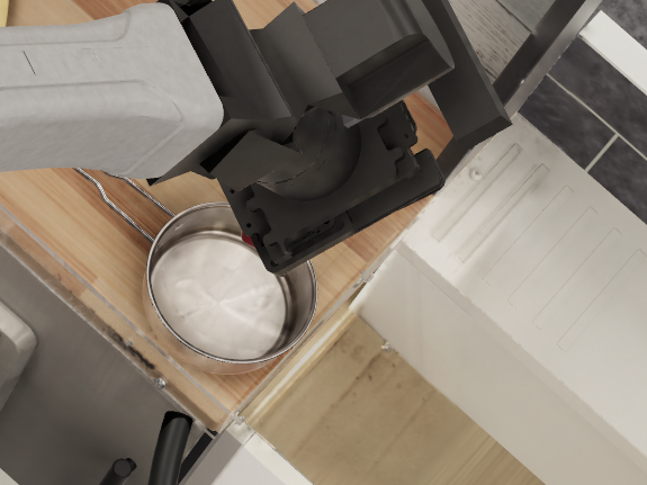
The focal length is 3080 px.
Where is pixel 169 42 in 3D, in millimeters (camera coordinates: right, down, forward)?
(-67, -88, 1345)

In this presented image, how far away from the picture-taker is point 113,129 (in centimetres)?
131.4

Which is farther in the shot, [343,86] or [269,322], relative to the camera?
[269,322]

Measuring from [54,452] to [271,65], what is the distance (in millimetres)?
526

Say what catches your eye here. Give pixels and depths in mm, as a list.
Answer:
- silver metal pot (223,292): 1717 mm

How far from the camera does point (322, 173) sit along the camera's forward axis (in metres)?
1.502

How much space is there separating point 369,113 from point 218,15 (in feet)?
0.330

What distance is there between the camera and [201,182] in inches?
68.66

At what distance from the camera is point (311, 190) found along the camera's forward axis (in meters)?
1.518

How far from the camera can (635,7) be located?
264.2 centimetres

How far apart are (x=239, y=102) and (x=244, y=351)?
36.5 cm

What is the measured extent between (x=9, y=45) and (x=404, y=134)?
32.0 cm

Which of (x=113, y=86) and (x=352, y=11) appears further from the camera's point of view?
(x=352, y=11)

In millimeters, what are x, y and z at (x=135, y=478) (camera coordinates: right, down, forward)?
(-112, 141, 1839)

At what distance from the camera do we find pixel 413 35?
4.632 ft

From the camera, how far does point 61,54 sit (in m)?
1.287

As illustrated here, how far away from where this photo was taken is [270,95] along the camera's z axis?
1.382 meters
